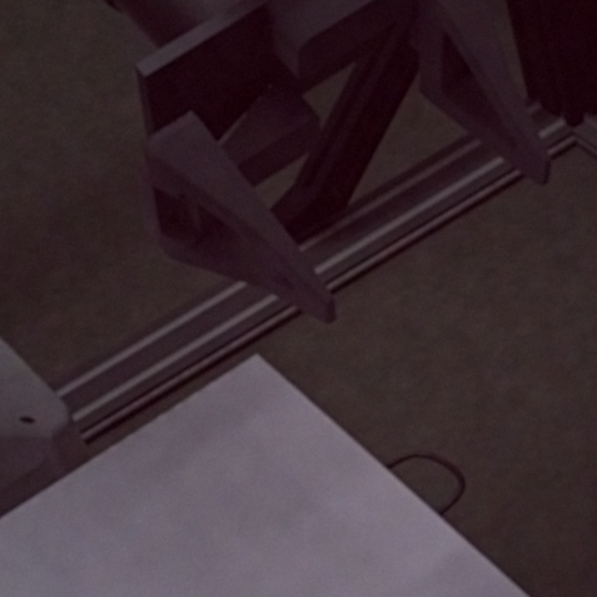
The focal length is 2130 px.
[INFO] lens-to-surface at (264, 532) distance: 88 cm
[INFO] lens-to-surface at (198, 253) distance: 73 cm
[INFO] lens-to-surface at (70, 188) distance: 221 cm
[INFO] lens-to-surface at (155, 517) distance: 90 cm
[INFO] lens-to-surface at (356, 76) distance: 195 cm
